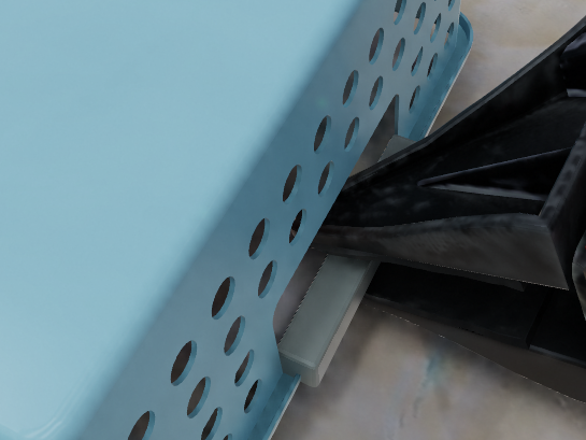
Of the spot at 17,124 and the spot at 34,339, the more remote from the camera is the spot at 17,124.
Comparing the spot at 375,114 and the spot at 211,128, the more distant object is the spot at 375,114.
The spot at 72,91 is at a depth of 15.5 cm.
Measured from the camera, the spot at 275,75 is 15.5 cm away.
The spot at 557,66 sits 20.4 cm from the camera.
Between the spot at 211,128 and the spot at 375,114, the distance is 7.3 cm.
